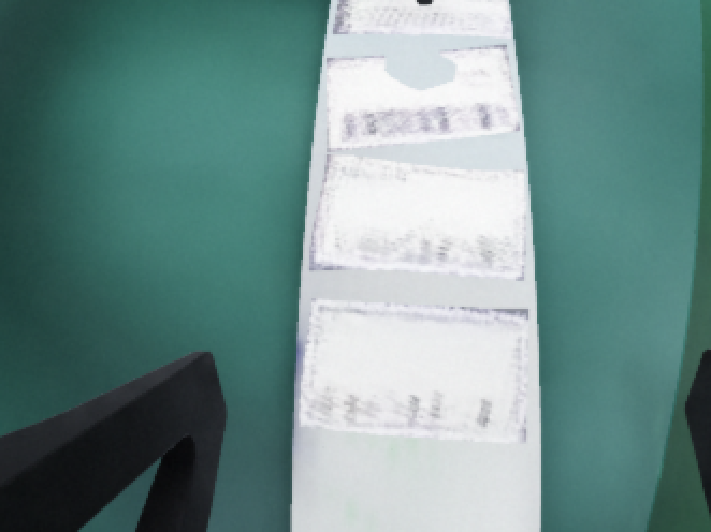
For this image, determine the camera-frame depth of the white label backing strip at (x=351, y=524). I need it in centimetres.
12.3 cm
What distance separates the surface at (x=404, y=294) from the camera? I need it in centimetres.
14.0 cm
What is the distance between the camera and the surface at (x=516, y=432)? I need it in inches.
4.9 in
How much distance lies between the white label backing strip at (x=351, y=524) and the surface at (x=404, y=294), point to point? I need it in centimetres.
6.0 cm
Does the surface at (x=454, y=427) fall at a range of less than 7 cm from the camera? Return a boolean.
false
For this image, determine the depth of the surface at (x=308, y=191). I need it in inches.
6.0 in
